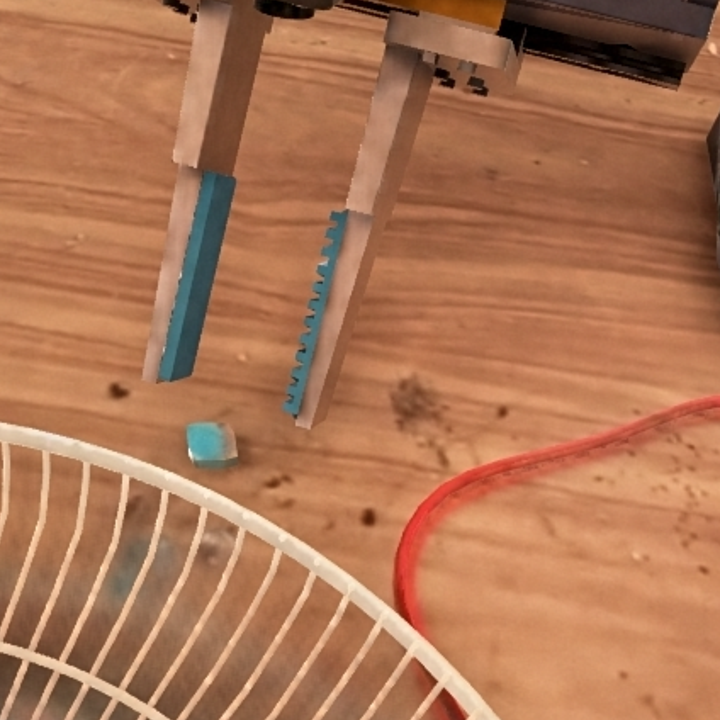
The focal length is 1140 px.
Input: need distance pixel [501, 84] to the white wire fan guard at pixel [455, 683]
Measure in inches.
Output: 5.1 inches.
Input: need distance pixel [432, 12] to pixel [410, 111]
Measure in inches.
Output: 0.9 inches.
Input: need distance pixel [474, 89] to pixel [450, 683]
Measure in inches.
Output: 5.3 inches.
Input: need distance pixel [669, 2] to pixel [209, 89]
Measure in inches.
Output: 3.8 inches.
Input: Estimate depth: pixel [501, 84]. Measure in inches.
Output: 10.1 inches.
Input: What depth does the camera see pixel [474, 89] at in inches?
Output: 10.6 inches.
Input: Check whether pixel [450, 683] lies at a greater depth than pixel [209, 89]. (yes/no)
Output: No.
